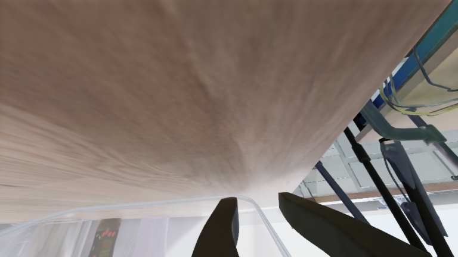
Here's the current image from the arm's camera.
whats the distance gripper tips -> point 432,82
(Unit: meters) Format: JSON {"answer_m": 0.354}
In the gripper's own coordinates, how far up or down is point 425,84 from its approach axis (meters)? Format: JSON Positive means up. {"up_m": 0.153}
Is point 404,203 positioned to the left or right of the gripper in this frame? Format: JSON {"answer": "right"}
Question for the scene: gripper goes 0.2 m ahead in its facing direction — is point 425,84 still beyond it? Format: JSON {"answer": false}
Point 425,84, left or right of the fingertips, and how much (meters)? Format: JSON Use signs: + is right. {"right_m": 0.314}
